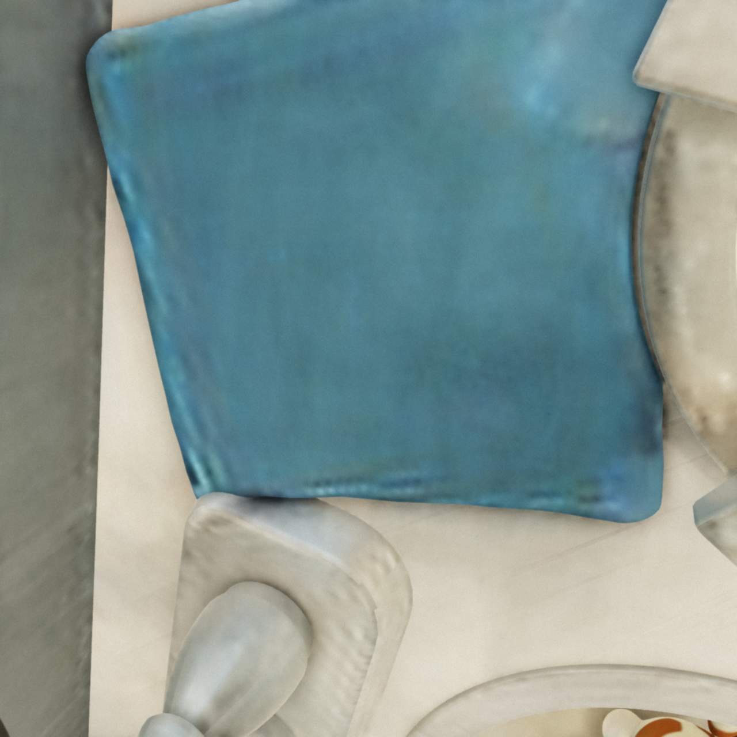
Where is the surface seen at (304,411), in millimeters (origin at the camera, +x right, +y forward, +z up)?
(-14, 144, -9)

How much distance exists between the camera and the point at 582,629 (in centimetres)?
14.8

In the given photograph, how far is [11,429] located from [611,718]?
7.43 inches

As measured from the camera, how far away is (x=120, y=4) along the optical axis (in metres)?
0.135

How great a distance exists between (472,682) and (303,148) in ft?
0.434

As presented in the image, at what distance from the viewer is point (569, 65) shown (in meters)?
0.102

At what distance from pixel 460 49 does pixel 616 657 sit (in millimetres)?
129

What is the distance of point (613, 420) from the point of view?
0.393 feet

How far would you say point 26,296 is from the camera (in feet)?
0.475

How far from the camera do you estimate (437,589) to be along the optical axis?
159 mm

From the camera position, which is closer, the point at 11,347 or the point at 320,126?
the point at 320,126

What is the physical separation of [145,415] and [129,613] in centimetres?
7.4

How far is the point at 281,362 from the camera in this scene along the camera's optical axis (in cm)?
14.2

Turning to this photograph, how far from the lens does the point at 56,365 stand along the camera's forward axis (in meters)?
0.162

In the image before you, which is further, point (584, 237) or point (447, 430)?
point (447, 430)

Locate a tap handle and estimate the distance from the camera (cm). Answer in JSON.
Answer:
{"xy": [228, 690], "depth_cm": 13.7}

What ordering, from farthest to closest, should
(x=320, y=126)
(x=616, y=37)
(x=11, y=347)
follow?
(x=11, y=347) → (x=320, y=126) → (x=616, y=37)

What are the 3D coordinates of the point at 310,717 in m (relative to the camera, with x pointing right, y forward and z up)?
(-0.015, 0.172, -0.091)
